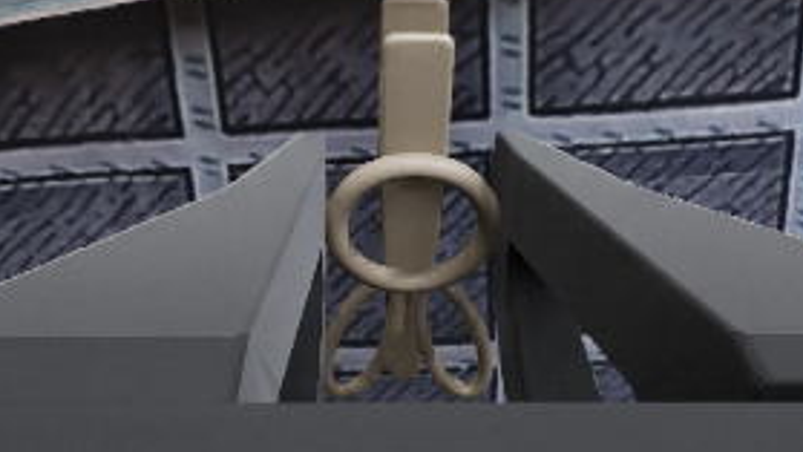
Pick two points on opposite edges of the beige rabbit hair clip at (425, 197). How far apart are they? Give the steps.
Real size ~ 1.8 cm
Opposite edges: (331, 196), (497, 198)
Size in the image = sqrt((497 - 331)**2 + (198 - 196)**2) = 166 px
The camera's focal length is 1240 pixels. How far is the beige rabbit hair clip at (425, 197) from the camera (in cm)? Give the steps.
Distance from the camera = focal length * real size / size in the image = 1240 * 1.8 / 166 = 13.4 cm
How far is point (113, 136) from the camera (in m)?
0.177
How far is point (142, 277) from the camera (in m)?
0.075
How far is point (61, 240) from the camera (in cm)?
18.7
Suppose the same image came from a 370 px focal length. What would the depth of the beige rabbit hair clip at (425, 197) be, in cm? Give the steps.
Distance from the camera = focal length * real size / size in the image = 370 * 1.8 / 166 = 4.0 cm
